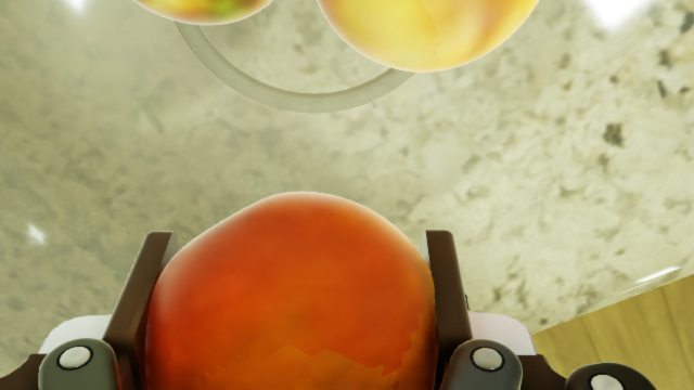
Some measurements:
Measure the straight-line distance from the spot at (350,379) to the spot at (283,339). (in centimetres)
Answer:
approx. 1.3 centimetres
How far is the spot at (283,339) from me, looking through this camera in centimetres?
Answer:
approx. 10.6 centimetres
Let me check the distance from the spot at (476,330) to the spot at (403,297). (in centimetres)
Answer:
approx. 1.6 centimetres
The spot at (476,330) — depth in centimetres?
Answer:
approx. 12.1 centimetres
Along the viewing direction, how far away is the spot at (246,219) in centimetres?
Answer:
approx. 12.2 centimetres
